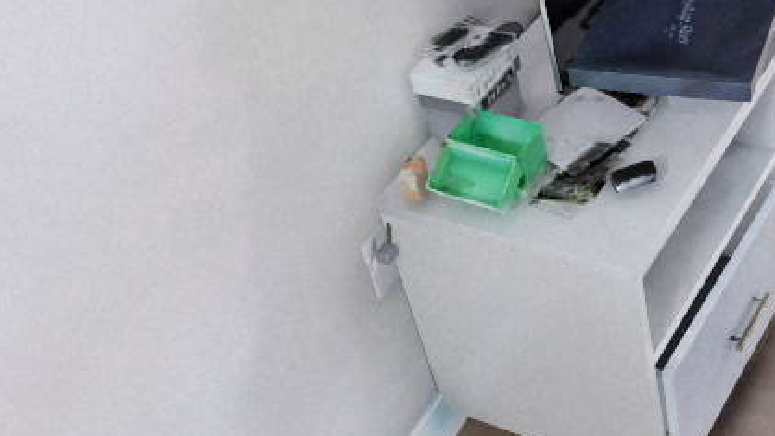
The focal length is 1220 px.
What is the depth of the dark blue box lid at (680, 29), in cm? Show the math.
Real size: about 27.5 cm
Edge pixels: (593, 22), (770, 37)
Apparent size = sqrt((770 - 593)^2 + (37 - 22)^2) = 178 px
Depth = focal length * real size / apparent size = 1220 * 27.5 / 178 = 188.5 cm
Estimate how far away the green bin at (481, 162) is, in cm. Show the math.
Real size: about 16.4 cm
Edge pixels: (441, 145), (544, 175)
Apparent size = sqrt((544 - 441)^2 + (175 - 145)^2) = 107 px
Depth = focal length * real size / apparent size = 1220 * 16.4 / 107 = 187.0 cm
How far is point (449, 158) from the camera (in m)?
1.871
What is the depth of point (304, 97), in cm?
170.0
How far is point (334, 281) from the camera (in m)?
1.851
